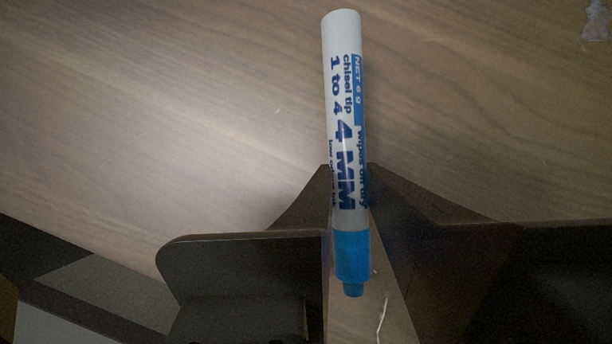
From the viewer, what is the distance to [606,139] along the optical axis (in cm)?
14.4

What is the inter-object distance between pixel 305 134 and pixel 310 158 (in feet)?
0.051

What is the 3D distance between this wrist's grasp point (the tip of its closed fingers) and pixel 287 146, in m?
0.050

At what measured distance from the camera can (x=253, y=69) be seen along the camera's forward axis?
5.77 inches

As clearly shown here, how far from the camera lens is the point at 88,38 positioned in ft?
0.484

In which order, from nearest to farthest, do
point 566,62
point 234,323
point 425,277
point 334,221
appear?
point 234,323, point 425,277, point 334,221, point 566,62

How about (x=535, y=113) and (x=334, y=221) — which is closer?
(x=334, y=221)

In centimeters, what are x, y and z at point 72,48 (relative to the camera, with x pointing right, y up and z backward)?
(-15.1, 8.0, -14.8)

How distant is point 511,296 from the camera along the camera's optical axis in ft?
0.138

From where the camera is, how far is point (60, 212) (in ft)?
0.502

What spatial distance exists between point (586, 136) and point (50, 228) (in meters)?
0.352

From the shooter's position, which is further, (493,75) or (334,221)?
(493,75)

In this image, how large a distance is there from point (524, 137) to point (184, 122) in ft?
0.713

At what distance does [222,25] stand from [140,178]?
112mm

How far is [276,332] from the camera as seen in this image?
0.038 meters

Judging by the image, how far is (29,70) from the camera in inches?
5.88

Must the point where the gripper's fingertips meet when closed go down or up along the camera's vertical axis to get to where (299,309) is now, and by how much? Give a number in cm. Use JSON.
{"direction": "down", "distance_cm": 2.4}

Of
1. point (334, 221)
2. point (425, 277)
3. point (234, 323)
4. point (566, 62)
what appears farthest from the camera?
point (566, 62)

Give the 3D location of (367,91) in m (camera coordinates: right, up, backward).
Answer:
(0.039, 0.051, -0.146)

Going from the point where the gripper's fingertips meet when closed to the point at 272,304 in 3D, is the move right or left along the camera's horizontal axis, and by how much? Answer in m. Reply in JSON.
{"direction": "left", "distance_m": 0.024}

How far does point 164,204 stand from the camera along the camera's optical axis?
0.151 meters

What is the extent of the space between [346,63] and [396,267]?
0.269ft

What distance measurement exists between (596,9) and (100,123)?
0.320 metres

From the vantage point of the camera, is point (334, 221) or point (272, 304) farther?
point (334, 221)

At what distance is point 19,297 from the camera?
3.180 ft

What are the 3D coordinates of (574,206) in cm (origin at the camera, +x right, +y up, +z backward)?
(17.1, -2.2, -14.6)

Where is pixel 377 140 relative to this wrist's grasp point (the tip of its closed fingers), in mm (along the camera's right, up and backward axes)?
(28, 21, -36)
